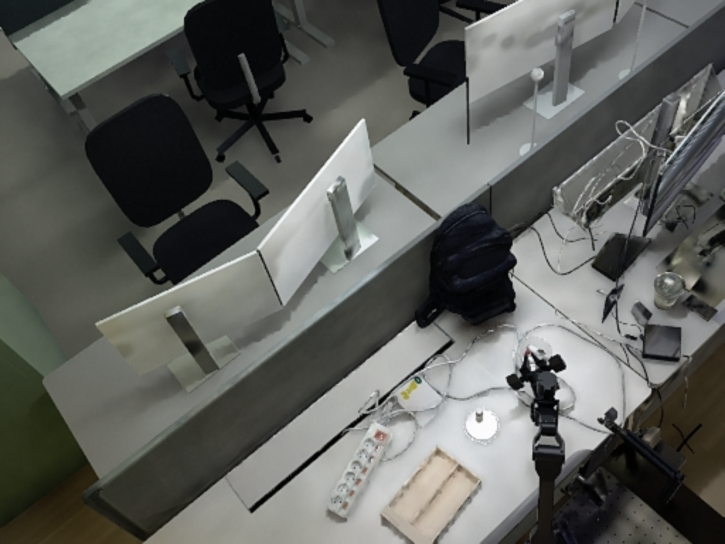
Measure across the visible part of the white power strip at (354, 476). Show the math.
Real size ≈ 33.7 cm
Edges: (335, 512), (386, 421)
Size in pixels = √((386 - 335)² + (512 - 421)²) = 104 px
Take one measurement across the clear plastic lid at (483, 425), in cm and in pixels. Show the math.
Real size ≈ 11.9 cm
Edges: (463, 425), (499, 425)
Size in pixels = 499 - 463 = 36 px
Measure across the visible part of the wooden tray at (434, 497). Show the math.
Real size ≈ 28.6 cm
Edges: (402, 533), (461, 463)
Size in pixels = √((461 - 402)² + (533 - 463)²) = 92 px
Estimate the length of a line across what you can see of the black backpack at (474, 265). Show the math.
Real size ≈ 28.1 cm
Edges: (430, 265), (515, 265)
Size in pixels = 515 - 430 = 85 px
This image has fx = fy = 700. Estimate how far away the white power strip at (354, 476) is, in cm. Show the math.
Distance from the camera = focal length × real size / size in pixels = 700 × 33.7 / 104 = 226.8 cm
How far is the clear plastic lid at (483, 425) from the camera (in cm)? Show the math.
Distance from the camera = focal length × real size / size in pixels = 700 × 11.9 / 36 = 231.4 cm
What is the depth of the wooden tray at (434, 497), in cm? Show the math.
Distance from the camera = focal length × real size / size in pixels = 700 × 28.6 / 92 = 217.6 cm
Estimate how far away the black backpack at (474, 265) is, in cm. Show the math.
Distance from the camera = focal length × real size / size in pixels = 700 × 28.1 / 85 = 231.4 cm
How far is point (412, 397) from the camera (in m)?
2.40
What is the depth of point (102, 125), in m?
2.87
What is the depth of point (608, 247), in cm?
261.9
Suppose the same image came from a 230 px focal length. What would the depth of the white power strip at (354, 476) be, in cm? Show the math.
Distance from the camera = focal length × real size / size in pixels = 230 × 33.7 / 104 = 74.5 cm
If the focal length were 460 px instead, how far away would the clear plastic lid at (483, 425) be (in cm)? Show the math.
Distance from the camera = focal length × real size / size in pixels = 460 × 11.9 / 36 = 152.1 cm
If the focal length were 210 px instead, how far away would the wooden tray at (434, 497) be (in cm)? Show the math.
Distance from the camera = focal length × real size / size in pixels = 210 × 28.6 / 92 = 65.3 cm
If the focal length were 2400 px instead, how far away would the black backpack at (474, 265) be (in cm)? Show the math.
Distance from the camera = focal length × real size / size in pixels = 2400 × 28.1 / 85 = 793.4 cm
